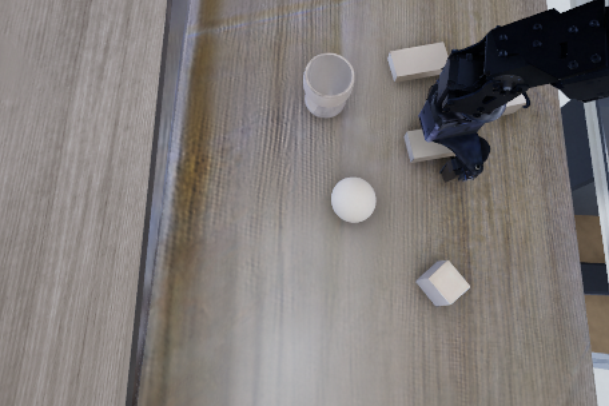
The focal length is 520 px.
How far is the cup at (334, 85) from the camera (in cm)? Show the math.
True size ≈ 4.7 cm
Edge pixels: (303, 85), (353, 85)
Size in pixels = 353 − 303 = 50 px
Distance from the camera = focal length × true size ÷ size in pixels = 520 × 4.7 ÷ 50 = 48.9 cm
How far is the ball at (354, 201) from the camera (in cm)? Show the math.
True size ≈ 4.1 cm
Edge pixels: (337, 184), (369, 216)
Size in pixels = √((369 − 337)² + (216 − 184)²) = 45 px
Distance from the camera = focal length × true size ÷ size in pixels = 520 × 4.1 ÷ 45 = 47.4 cm
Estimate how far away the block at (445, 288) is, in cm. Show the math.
True size ≈ 3.7 cm
Edge pixels: (429, 268), (456, 300)
Size in pixels = √((456 − 429)² + (300 − 268)²) = 42 px
Distance from the camera = focal length × true size ÷ size in pixels = 520 × 3.7 ÷ 42 = 45.8 cm
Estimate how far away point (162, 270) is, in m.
0.486
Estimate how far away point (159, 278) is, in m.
0.484
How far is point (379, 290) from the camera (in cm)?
48.7
